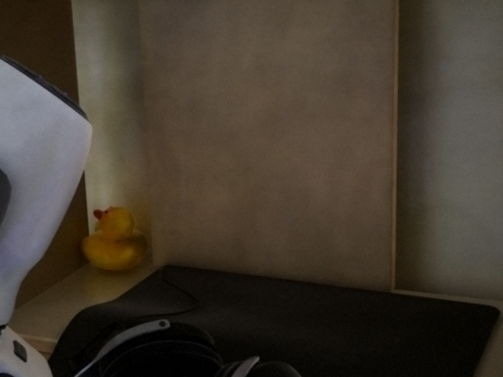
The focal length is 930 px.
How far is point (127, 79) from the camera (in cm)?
117.5
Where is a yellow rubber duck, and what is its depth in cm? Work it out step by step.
Location: (123, 250)
Edges: (104, 269), (128, 210)
Apparent size = sqrt((128 - 104)^2 + (269 - 210)^2) = 64 px
Actual size: about 7.9 cm
Depth = focal length * actual size / apparent size = 930 * 7.9 / 64 = 114.8 cm
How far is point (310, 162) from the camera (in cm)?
104.6
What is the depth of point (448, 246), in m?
1.056
